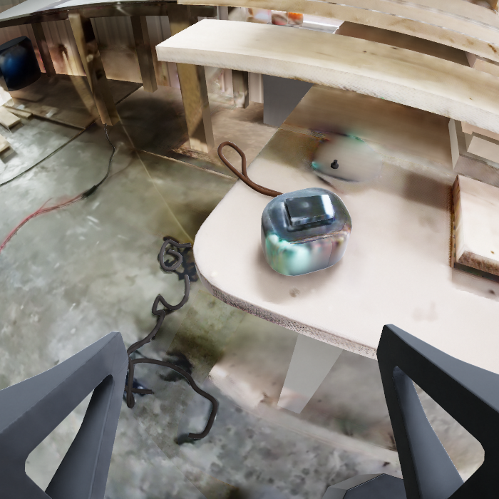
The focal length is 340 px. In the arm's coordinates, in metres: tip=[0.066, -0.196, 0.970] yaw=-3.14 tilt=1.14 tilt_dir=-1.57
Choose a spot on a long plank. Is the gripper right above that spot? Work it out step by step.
Long plank: pixel (379, 73)
Spot straight below the gripper: (254, 457)
Error right in the picture: about 0.124 m
Error up in the picture: about 0.240 m
Picture right, in the arm's axes = (cos(yaw), sin(yaw)) = (cos(-3.14), sin(-3.14)) = (-1.000, -0.002)
Picture up, in the arm's axes = (-sin(yaw), cos(yaw)) = (0.002, -1.000)
Move = error right * picture right + error up * picture up = 0.124 * (-1.000, -0.002) + 0.240 * (0.002, -1.000) = (-0.124, -0.240) m
New position = tip + move = (0.066, -0.196) + (-0.124, -0.240) = (-0.058, -0.436) m
Length of the move = sqrt((-0.124)^2 + (-0.240)^2) = 0.270 m
Lined up (within 0.02 m)? 0.270 >= 0.02, so no
